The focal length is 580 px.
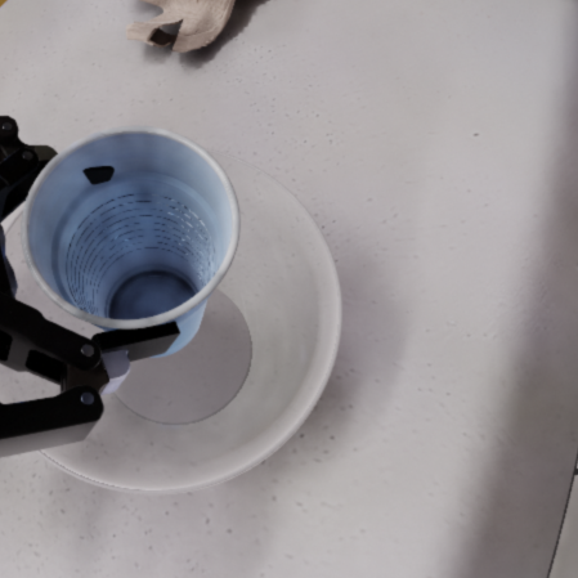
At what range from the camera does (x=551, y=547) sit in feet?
1.07

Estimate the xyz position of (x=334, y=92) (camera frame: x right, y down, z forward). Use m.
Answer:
(0.037, -0.166, 0.464)

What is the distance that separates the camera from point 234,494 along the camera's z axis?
340 millimetres

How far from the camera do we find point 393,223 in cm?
41.7

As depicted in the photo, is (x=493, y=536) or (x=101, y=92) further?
(x=101, y=92)

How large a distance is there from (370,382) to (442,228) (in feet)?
0.43

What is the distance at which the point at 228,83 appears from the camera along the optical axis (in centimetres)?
46.3

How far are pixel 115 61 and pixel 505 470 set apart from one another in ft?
1.48

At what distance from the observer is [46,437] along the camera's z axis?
18.8 centimetres

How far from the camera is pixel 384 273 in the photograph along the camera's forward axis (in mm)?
401

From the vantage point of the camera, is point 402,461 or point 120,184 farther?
point 402,461

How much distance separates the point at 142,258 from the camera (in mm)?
333

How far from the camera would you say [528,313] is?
0.39 metres

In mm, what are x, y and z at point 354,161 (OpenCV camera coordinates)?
(51, -99, 437)

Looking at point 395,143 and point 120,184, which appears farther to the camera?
point 395,143

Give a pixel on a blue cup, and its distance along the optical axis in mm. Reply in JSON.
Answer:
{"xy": [153, 210], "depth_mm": 294}

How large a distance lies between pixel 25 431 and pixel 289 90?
0.37 metres

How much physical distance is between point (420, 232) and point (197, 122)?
0.20 meters
